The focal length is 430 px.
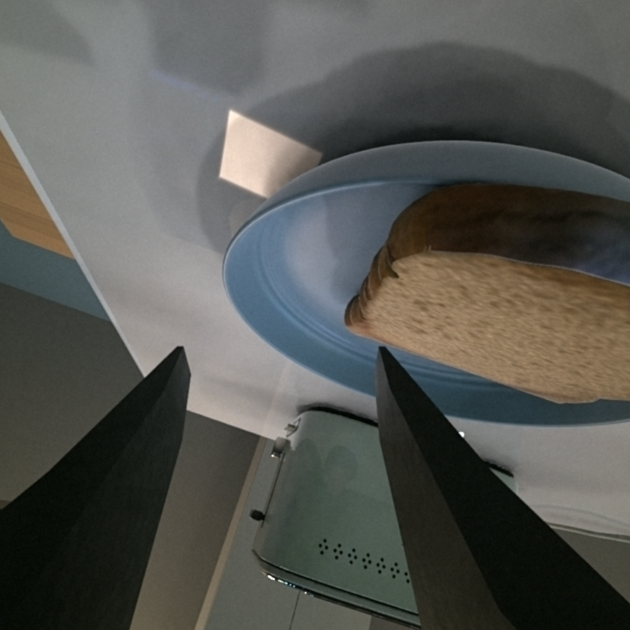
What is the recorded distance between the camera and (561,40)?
0.109 metres

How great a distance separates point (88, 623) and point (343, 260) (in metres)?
0.173

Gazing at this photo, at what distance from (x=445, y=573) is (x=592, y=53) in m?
0.125

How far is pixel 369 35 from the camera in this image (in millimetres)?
121

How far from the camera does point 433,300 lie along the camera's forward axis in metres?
0.141

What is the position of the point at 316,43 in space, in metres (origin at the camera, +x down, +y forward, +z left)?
(-0.080, 0.127, 0.000)

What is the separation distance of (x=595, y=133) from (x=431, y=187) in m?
0.049

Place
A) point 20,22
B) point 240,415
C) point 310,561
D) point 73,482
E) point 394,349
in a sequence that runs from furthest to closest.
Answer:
point 240,415, point 310,561, point 394,349, point 20,22, point 73,482

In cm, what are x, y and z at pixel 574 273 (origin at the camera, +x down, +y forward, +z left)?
(-0.9, 9.3, -5.5)

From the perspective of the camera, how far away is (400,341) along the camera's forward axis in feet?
0.713

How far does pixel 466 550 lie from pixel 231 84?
0.151 m

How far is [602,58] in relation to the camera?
110 millimetres

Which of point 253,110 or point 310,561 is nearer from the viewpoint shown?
point 253,110

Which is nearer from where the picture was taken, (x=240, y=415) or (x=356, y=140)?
(x=356, y=140)

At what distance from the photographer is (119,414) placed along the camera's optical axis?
0.078 m

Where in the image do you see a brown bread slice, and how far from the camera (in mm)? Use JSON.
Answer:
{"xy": [550, 264], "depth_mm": 94}

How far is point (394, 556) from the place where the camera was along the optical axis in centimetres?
42.6

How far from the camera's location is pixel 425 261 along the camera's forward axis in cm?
11.3
